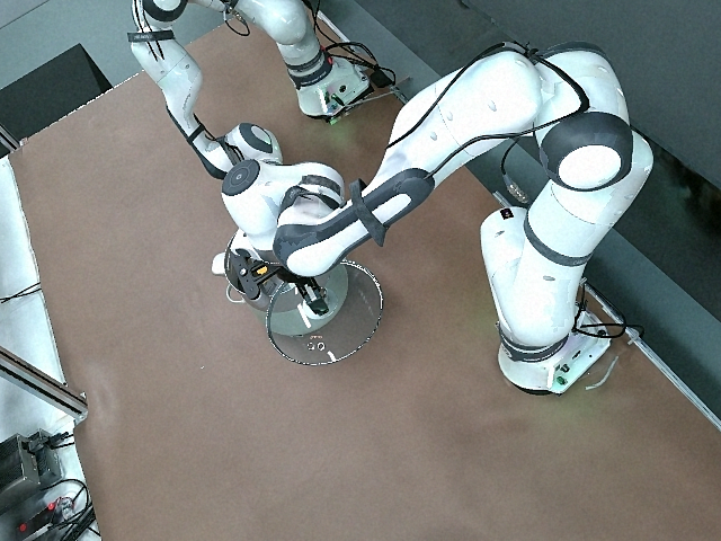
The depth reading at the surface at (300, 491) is 4.4 ft.
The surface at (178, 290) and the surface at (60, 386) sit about 1.3 ft from each other.
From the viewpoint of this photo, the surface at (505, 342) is 4.1 ft away.
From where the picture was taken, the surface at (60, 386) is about 5.0 ft away.
